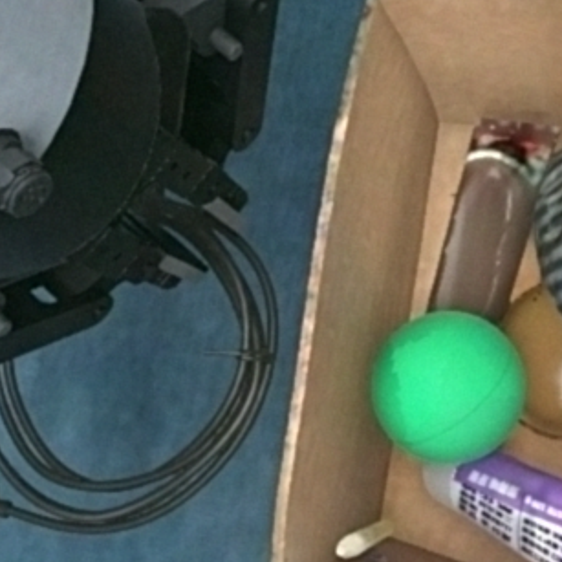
Which is closest to the camera between the grey cable at (185, 218) and point (59, 306)?
Answer:
point (59, 306)
Point (559, 77) from point (326, 279), distance (cm)? Just the number.
Answer:
14.2
Need depth of the green ball at (456, 370) from the camera. (Unit: cm) Just the number.
Answer:
43.0
Please determine how far apart the green ball at (456, 370) and point (259, 6) are. (Unit: cm) Just the number.
Answer:
20.6
Depth-wise, point (323, 348) or point (63, 249): which comes first?
Answer:
point (63, 249)
